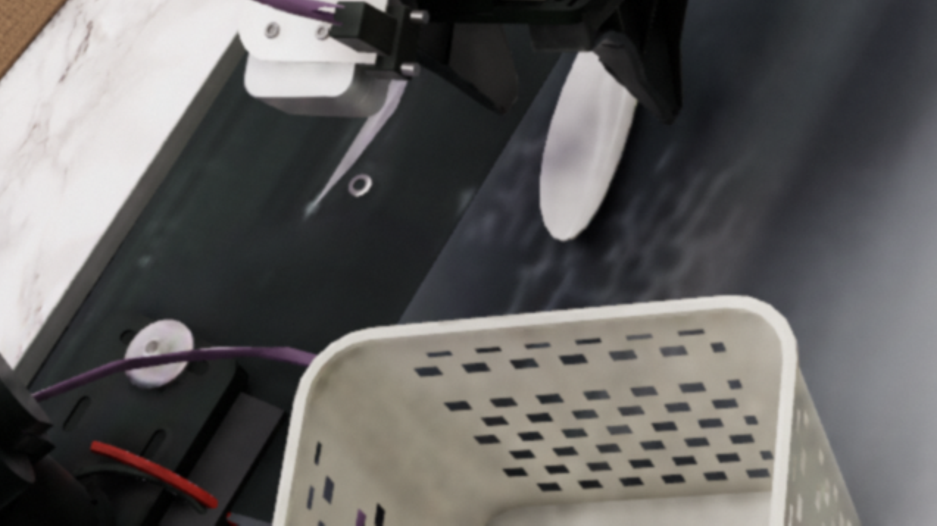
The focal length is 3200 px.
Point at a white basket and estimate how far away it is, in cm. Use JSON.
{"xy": [375, 431], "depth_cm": 106.0}
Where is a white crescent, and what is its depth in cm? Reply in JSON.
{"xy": [572, 193], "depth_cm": 115.2}
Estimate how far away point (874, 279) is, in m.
1.093
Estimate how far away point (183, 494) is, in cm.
115.8
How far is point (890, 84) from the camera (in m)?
1.136
